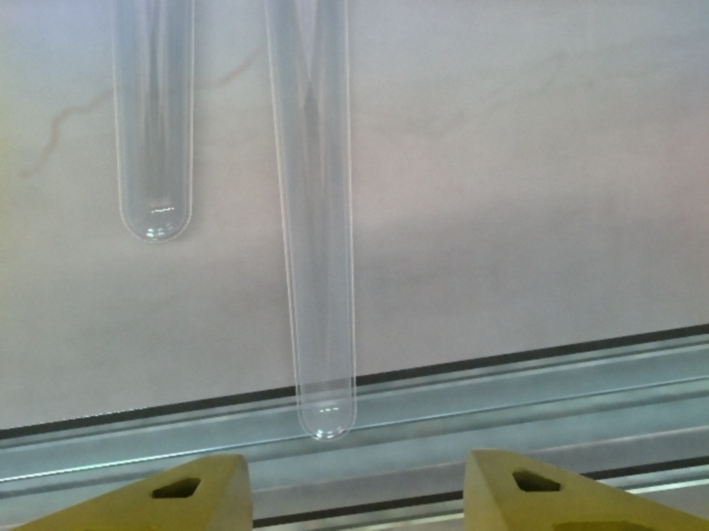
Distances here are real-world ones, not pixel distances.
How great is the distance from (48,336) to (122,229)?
0.106 ft

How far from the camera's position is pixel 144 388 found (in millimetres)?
153

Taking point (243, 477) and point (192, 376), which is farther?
point (192, 376)

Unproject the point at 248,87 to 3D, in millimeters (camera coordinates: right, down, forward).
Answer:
(-20, -33, 123)

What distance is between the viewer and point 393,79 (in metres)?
0.123

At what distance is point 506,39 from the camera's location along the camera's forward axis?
121mm

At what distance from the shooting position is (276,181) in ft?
0.432

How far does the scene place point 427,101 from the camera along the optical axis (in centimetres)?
12.5

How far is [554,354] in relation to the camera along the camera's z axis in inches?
6.97

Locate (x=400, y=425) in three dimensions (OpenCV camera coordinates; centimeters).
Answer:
(1.3, 4.5, 19.0)

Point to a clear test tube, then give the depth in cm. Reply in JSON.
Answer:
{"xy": [309, 200], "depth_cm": 11.9}

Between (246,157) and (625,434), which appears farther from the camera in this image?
(625,434)

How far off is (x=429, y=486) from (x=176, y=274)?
0.084m

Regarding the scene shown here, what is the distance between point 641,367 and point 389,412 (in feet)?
0.216

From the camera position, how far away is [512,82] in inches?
4.89

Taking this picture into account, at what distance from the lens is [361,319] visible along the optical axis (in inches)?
5.77

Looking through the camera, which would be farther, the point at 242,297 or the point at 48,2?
the point at 242,297
